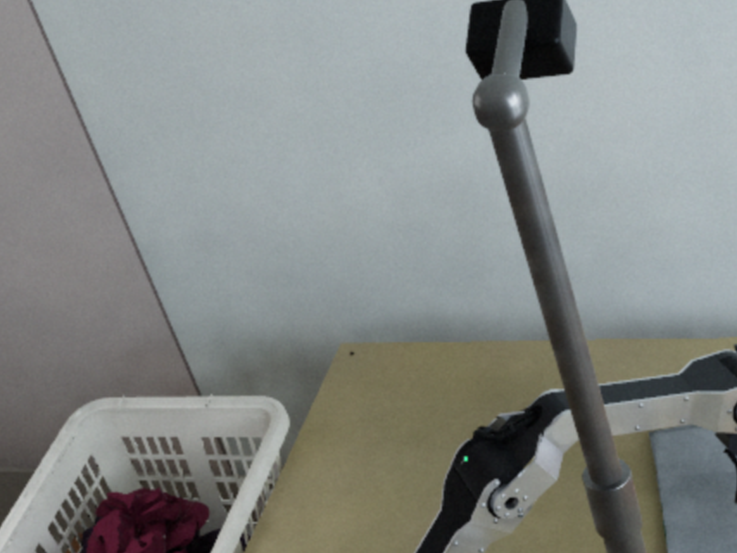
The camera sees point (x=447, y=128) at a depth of 6 ft.
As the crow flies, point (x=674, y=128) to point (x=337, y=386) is 2 ft.
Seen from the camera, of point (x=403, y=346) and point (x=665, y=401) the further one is point (x=403, y=346).
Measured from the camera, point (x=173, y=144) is 7 ft away.
